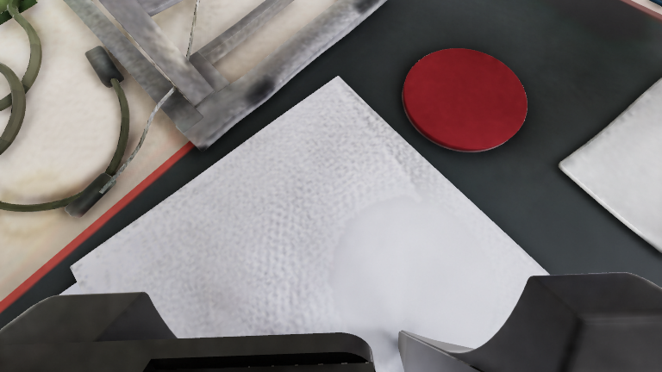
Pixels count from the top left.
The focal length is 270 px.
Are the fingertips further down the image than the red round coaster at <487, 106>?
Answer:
Yes.
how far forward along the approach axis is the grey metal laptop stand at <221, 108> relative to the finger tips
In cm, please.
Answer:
Looking down the gripper's axis, the fingertips are behind the grey metal laptop stand at <221, 108> by 9.0cm.
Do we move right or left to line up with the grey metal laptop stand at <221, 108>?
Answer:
Measured against the claw, the grey metal laptop stand at <221, 108> lies left.
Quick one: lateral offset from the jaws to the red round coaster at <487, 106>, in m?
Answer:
The lateral offset of the red round coaster at <487, 106> from the gripper fingertips is 0.104m to the right.
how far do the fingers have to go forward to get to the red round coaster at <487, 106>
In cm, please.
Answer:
The approach depth from the fingertips to the red round coaster at <487, 106> is about 9.0cm.
